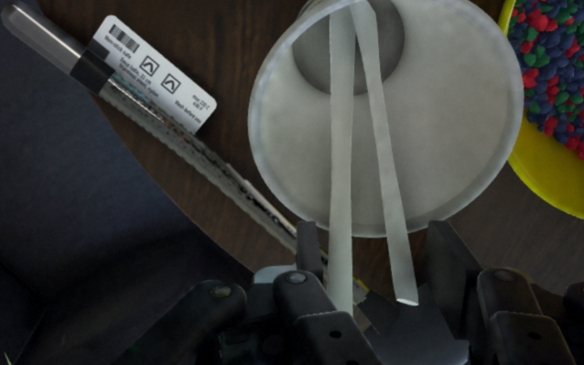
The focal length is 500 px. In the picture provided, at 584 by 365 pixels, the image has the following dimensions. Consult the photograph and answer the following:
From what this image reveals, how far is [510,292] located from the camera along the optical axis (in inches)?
4.63

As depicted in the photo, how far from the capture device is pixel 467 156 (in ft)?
0.60

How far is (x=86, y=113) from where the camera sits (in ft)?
3.13

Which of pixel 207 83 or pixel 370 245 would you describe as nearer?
pixel 207 83

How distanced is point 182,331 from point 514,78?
0.12 metres

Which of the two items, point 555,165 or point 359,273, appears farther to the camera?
point 359,273

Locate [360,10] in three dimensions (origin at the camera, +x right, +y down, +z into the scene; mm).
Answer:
(31, -80, 232)

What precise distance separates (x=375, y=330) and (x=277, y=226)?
81 mm

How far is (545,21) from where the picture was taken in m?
0.23

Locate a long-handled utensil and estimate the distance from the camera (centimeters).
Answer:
(126,58), 25.9 centimeters

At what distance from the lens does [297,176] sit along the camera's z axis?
0.19 metres

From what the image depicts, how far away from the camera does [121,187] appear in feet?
3.40

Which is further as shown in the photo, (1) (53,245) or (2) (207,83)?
(1) (53,245)

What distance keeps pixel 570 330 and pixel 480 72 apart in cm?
9.4

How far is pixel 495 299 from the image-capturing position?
0.376ft

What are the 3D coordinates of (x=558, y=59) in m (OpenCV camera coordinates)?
(0.126, -0.058, 0.240)

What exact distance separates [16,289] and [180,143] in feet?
3.47

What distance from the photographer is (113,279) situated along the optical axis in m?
1.15

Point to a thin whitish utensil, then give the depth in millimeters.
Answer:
[389, 177], 185 millimeters
